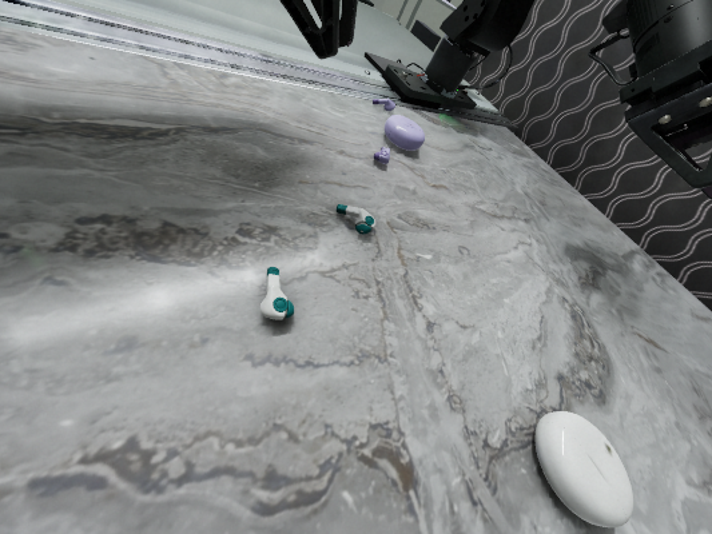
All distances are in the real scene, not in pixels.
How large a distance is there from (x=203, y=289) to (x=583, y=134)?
75.0 cm

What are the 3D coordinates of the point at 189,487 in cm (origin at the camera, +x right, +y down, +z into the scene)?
(-5.7, 7.4, 8.6)

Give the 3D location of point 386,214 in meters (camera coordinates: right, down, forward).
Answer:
(0.024, -0.044, 0.223)

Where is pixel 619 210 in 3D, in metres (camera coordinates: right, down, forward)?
(0.522, -0.113, 0.550)

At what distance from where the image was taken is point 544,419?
15.6cm

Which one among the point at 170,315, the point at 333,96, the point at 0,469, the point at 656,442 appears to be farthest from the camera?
the point at 333,96

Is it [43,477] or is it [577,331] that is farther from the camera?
[577,331]

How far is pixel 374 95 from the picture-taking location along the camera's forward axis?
0.382 meters

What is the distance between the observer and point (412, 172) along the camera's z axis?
286mm

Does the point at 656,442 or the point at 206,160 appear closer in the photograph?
the point at 206,160

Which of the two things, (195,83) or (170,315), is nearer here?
(170,315)

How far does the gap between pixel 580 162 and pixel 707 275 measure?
0.950 feet

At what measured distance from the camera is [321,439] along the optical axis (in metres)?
0.111

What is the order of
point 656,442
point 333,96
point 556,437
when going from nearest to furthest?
point 556,437 < point 656,442 < point 333,96

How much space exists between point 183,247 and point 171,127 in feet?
0.336

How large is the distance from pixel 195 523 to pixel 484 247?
268 mm

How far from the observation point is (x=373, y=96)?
1.210 feet

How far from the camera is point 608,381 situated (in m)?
0.221

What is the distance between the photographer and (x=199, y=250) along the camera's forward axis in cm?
13.5

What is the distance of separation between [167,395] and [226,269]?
0.201 ft

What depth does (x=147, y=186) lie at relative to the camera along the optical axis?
0.143 metres

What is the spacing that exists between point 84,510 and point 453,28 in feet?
1.835

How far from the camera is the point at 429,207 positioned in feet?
0.851
